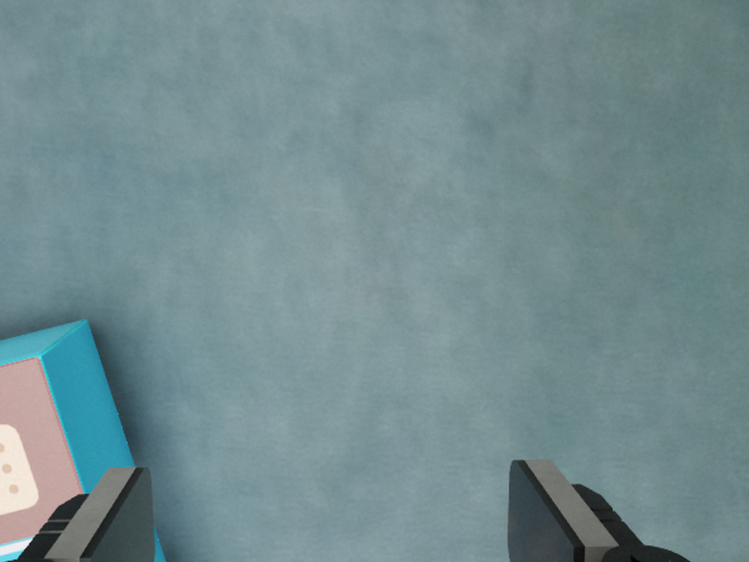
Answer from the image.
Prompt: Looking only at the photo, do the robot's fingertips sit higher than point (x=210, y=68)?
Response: No

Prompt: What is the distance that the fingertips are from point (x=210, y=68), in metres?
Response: Approx. 0.184 metres

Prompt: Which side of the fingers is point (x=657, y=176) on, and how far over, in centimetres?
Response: 12.4 centimetres to the right

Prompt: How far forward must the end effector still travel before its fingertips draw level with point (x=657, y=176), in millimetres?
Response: Approx. 151 millimetres

